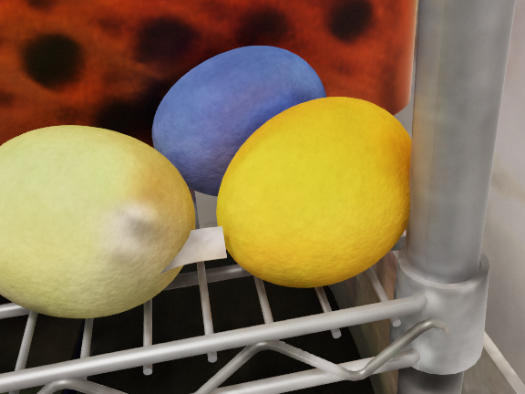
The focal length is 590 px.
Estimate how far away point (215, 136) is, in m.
0.222
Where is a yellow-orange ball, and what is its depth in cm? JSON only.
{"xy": [287, 204], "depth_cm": 17.5}
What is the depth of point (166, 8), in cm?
23.2
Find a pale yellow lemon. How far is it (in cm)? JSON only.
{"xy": [46, 227], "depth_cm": 16.8}
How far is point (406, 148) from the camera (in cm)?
19.2
